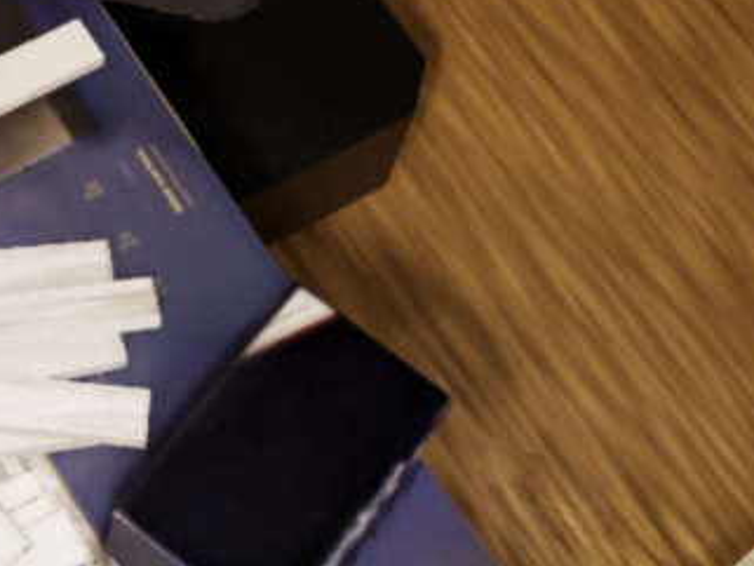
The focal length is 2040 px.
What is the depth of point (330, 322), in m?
1.972
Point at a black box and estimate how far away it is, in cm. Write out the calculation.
Pixel: (261, 499)
Edges: (192, 411), (359, 536)
Apparent span = √((359 − 192)² + (536 − 411)²) = 209 px
Physical span ≈ 19.3 cm
Depth = focal length × physical span / apparent span = 2040 × 19.3 / 209 = 188.4 cm
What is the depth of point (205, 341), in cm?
207.9
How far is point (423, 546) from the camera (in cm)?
200.3
